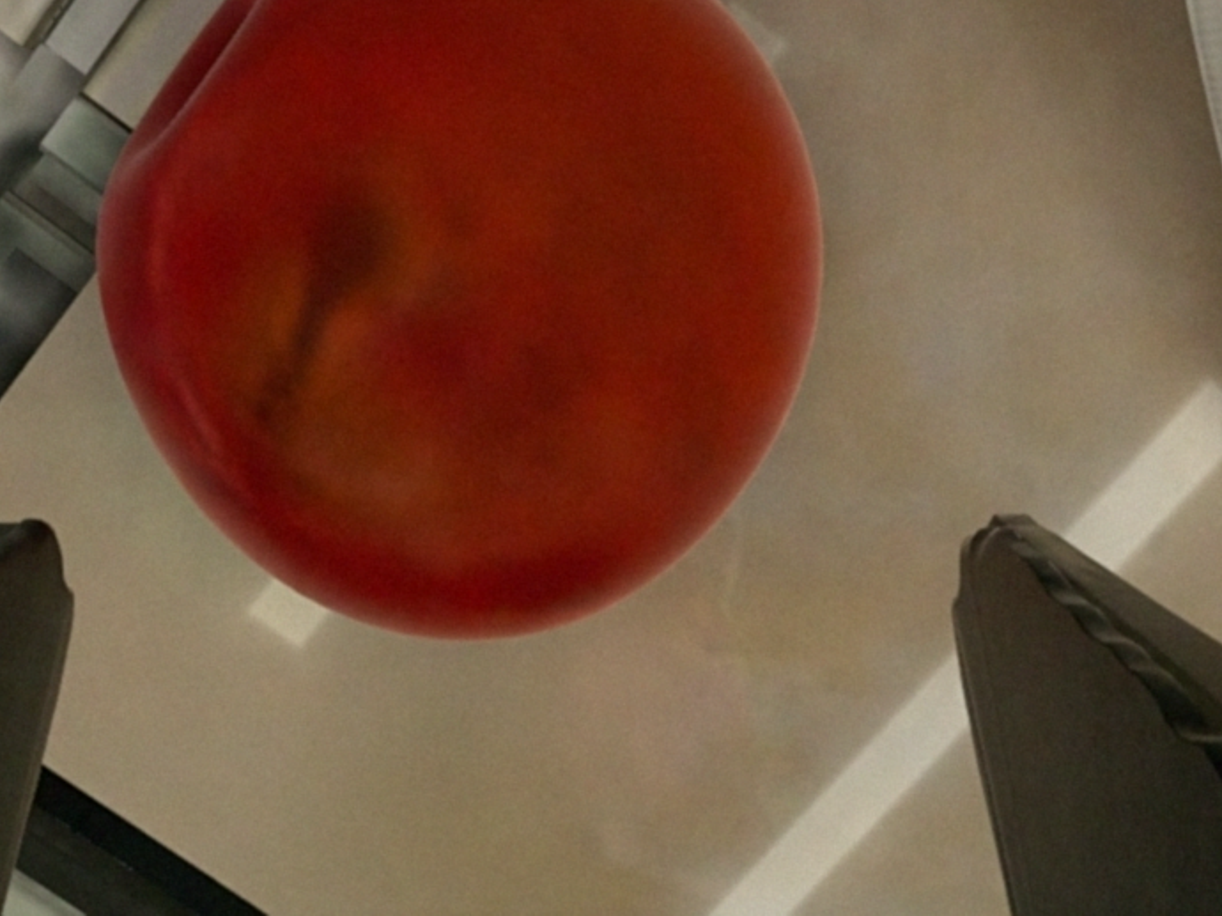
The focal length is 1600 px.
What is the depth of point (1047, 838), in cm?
12.4
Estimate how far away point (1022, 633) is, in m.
0.129
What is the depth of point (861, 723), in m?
0.231
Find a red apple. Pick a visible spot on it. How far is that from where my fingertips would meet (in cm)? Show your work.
Where the fingertips would meet: pixel (498, 499), depth ≈ 14.2 cm
Red apple: pixel (452, 321), depth ≈ 13.7 cm
Ahead = object depth − fingertip depth = 13.7 − 14.2 = -0.5 cm
Right of the fingertips ≈ -0.4 cm
Down from the fingertips ≈ -1.6 cm
Distance = √(ahead² + right² + down²) = √((-0.5)² + (-0.4)² + (-1.6)²) = 1.7 cm
